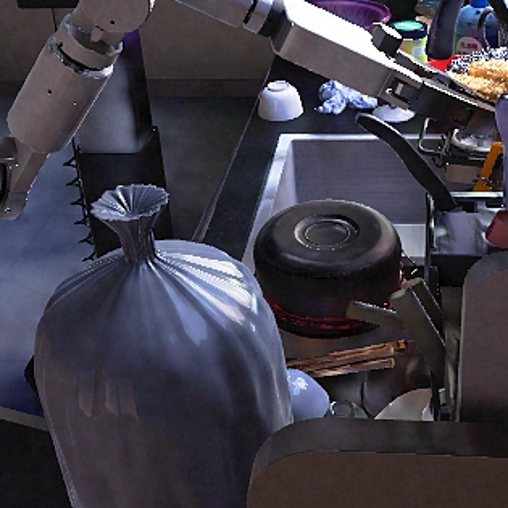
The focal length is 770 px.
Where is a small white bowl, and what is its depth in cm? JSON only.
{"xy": [276, 94], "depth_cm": 164.8}
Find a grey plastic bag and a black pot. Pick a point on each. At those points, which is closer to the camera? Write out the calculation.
Grey plastic bag: at (160, 479), depth ≈ 58.7 cm
Black pot: at (315, 244), depth ≈ 104.6 cm
Depths: 58.7 < 104.6
Closer: grey plastic bag
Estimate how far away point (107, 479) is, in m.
0.601
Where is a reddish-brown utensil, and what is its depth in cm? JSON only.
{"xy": [505, 231], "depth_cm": 64.1}
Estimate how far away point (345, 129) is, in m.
1.602
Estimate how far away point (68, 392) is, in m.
0.584
